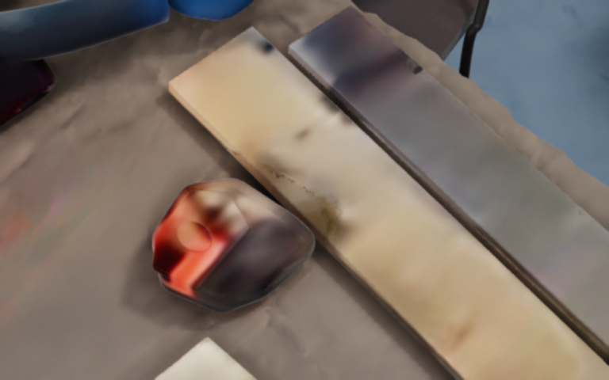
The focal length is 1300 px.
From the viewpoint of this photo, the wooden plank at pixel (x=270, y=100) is 87.6 cm away.
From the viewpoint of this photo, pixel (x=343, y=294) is 81.9 cm away.
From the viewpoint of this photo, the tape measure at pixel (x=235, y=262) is 79.0 cm away.
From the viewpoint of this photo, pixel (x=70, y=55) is 90.0 cm away.
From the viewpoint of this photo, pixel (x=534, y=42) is 206.5 cm away.
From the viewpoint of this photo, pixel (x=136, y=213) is 83.7 cm away.
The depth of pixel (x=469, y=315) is 80.2 cm.
